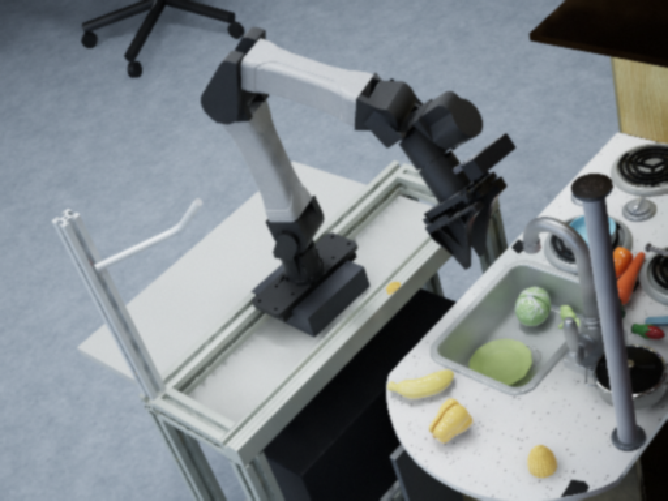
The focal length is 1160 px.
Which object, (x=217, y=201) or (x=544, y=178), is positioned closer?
(x=544, y=178)

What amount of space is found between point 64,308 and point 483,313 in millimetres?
1521

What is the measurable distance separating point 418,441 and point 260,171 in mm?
480

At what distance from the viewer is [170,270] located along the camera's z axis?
7.047ft

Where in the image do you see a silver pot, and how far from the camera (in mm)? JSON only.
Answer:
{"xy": [655, 394], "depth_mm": 1560}

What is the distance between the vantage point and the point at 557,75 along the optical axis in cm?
326.1

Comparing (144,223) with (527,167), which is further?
(144,223)

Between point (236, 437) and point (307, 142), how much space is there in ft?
5.614

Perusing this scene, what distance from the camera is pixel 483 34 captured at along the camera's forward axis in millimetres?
3531

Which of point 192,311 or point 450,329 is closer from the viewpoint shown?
point 450,329

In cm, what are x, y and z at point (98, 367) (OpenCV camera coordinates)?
(-56.9, 28.2, 280.5)

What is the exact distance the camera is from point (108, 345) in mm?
2029

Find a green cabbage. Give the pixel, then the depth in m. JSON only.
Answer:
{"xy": [531, 305], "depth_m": 1.804}

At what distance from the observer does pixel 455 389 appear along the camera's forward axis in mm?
1688

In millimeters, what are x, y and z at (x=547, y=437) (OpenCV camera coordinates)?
(290, 255, 1578)

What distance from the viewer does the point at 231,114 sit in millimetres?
1695

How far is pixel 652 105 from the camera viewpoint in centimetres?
196.2

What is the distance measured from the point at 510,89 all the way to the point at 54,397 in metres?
1.501

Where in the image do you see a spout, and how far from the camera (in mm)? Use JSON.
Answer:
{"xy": [565, 232], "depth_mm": 1538}

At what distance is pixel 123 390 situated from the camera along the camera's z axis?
8.917 ft
